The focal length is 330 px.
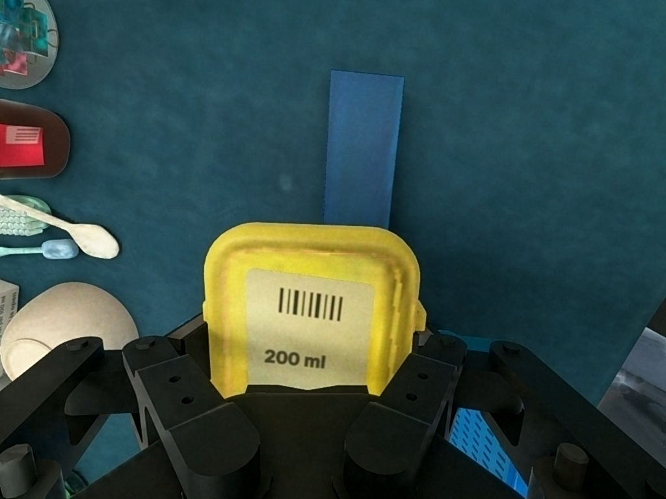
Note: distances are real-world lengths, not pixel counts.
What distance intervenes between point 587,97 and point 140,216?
1.296 feet

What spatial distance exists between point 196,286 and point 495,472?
29.8 cm

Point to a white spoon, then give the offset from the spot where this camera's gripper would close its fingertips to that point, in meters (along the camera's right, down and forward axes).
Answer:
(98, 240), offset (-0.217, -0.039, 0.169)

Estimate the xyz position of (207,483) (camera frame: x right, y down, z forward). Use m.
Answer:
(-0.019, 0.035, 0.050)

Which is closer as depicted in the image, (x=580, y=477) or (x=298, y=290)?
(x=580, y=477)

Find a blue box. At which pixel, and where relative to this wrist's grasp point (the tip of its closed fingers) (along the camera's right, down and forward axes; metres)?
(367, 159), offset (0.035, -0.097, 0.095)

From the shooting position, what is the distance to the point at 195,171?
300 millimetres

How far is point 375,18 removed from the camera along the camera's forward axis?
10.27 inches

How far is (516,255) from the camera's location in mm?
294

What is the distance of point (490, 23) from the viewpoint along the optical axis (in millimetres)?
255

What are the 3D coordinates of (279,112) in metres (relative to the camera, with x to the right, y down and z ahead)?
(-0.046, -0.117, 0.283)

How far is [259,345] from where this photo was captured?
118 millimetres

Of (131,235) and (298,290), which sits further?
(131,235)

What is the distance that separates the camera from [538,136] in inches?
10.66

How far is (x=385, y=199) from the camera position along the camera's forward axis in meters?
0.253

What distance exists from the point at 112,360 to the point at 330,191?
0.609ft

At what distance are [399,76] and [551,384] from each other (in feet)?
0.703

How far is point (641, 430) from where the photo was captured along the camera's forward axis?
411 millimetres
